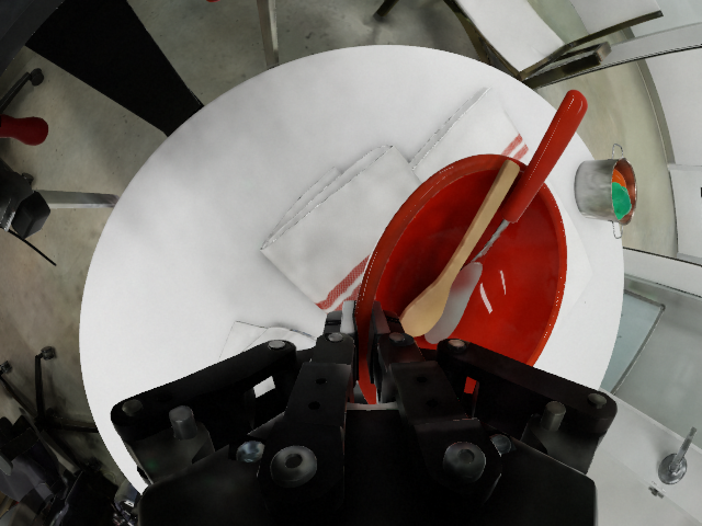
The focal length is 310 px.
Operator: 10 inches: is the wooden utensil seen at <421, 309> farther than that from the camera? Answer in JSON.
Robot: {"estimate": false}
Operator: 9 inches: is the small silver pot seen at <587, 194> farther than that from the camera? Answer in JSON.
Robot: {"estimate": true}
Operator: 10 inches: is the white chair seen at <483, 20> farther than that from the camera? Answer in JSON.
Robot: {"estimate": true}
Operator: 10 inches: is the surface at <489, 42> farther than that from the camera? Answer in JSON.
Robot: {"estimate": true}
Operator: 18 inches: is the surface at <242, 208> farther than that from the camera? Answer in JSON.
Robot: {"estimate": false}
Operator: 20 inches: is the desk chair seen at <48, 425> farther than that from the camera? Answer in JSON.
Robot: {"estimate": true}
